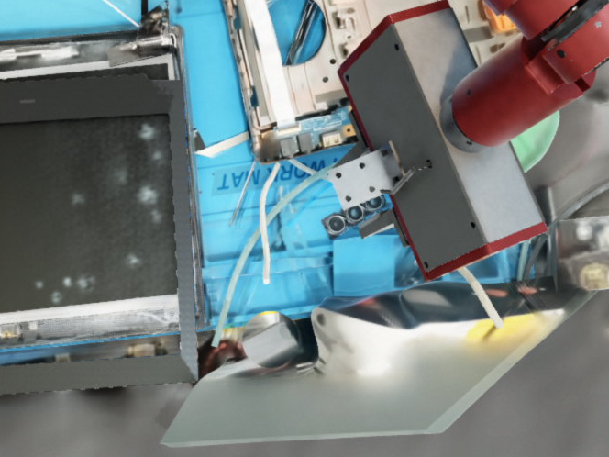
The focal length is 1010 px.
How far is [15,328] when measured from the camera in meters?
0.757

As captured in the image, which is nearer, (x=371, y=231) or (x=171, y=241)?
(x=371, y=231)

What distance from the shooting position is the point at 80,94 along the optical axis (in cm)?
77.6

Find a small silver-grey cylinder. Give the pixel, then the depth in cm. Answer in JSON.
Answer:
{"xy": [276, 348], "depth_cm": 74.7}

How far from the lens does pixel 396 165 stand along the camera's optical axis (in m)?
0.622

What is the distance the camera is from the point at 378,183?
0.635 meters

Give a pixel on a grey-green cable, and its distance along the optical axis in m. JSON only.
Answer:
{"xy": [226, 302], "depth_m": 0.753}

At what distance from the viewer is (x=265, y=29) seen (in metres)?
0.775

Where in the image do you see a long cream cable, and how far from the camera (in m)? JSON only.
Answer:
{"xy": [499, 322], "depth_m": 0.684}

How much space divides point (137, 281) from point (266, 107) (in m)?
0.163

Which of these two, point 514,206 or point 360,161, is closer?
point 514,206

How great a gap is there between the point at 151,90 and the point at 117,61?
0.035 metres

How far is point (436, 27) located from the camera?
1.940 feet

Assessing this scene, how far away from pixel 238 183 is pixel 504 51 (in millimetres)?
323

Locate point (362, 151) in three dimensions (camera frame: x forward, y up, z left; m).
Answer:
(0.676, 0.051, -0.039)

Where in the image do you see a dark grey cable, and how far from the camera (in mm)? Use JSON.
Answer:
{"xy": [535, 253], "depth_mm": 769}

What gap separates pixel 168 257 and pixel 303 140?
134mm

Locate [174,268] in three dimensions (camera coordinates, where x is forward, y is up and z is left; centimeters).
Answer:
(76.3, -3.0, 9.8)

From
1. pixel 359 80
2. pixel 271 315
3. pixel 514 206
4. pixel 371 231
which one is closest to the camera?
pixel 514 206

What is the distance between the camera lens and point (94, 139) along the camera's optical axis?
77.5 cm

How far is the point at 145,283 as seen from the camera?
761 millimetres
